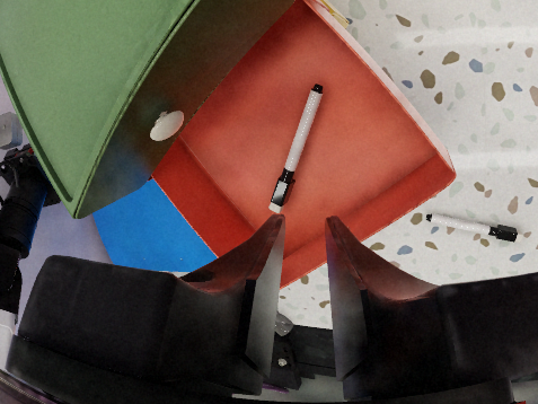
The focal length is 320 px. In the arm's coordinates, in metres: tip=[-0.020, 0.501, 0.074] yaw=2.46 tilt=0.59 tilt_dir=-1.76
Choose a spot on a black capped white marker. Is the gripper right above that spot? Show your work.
Black capped white marker: at (472, 227)
Where the gripper would land: (352, 144)
Gap right in the picture ≈ 0.122 m
Gap up in the picture ≈ -0.093 m
Picture right, in the arm's axes = (cos(yaw), sin(yaw)) = (cos(2.46), sin(2.46)) = (-0.777, 0.630)
Picture up, in the arm's axes = (-sin(yaw), cos(yaw)) = (-0.630, -0.777)
Move = gap right * picture right + gap up * picture up = 0.122 * (-0.777, 0.630) + (-0.093) * (-0.630, -0.777) = (-0.036, 0.149) m
Goal = tip + move = (-0.020, 0.501) + (-0.036, 0.149) = (-0.056, 0.650) m
Length of the move = sqrt((-0.036)^2 + 0.149^2) = 0.153 m
Lined up (within 0.02 m)? 0.153 >= 0.02, so no
